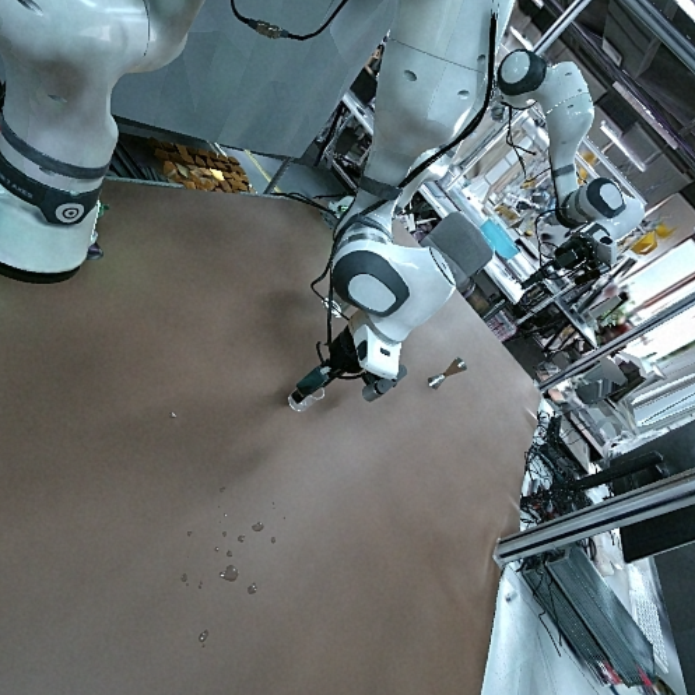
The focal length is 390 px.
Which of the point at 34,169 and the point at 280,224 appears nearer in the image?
the point at 34,169

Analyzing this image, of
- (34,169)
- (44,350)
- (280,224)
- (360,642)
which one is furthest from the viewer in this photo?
(280,224)

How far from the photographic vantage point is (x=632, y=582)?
1324 mm

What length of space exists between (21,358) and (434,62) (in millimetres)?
599

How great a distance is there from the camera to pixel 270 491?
634 millimetres

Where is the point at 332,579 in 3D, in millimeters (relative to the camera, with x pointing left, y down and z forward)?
(25, 366, 613)

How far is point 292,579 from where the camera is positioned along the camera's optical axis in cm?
57.3

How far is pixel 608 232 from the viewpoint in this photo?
1030mm

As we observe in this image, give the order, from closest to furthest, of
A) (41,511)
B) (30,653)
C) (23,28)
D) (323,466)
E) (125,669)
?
(23,28)
(30,653)
(125,669)
(41,511)
(323,466)

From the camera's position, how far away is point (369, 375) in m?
0.636

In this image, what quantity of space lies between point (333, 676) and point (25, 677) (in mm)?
358

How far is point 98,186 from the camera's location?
53.5cm

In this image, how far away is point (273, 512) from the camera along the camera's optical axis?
0.615 metres

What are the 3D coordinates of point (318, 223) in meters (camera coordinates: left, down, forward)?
(0.104, -0.435, 1.367)

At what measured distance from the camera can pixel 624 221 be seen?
1.032 meters

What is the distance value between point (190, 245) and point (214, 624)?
27.85 inches

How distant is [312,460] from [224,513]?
201 mm

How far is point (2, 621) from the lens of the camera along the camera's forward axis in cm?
36.9

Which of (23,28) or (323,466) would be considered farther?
(323,466)

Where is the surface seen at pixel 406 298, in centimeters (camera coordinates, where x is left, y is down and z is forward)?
(-8.3, -6.9, 55.2)

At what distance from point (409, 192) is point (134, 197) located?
32.65 inches

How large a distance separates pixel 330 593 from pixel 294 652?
0.097m
